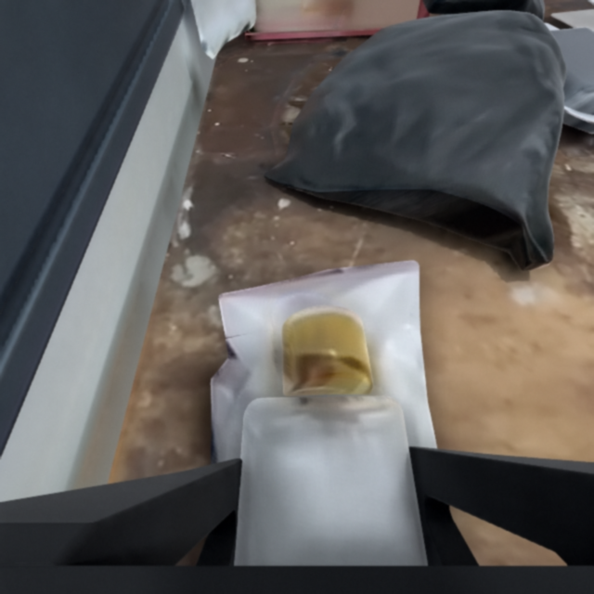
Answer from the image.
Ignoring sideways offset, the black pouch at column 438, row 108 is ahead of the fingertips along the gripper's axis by 53 mm.
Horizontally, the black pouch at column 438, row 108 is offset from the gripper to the right.
